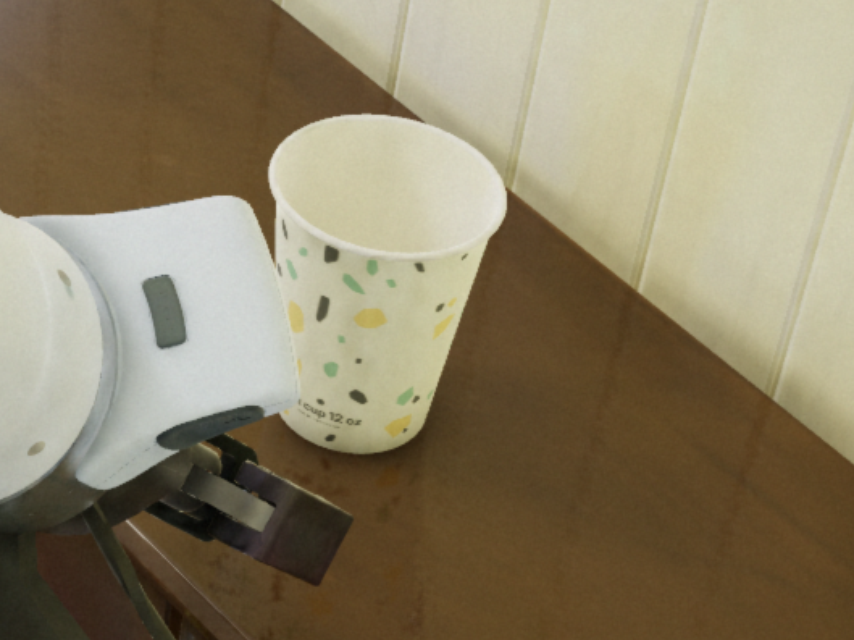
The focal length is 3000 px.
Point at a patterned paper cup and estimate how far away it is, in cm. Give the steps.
Position in the image: (391, 298)
Opposite edges: (384, 114), (399, 445)
Apparent span = √((399 − 384)² + (445 − 114)²) = 331 px
True span ≈ 12.7 cm
Distance from the camera = focal length × true span / apparent span = 3000 × 12.7 / 331 = 115.1 cm
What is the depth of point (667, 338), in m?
1.238
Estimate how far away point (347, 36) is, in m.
1.392
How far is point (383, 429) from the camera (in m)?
1.147
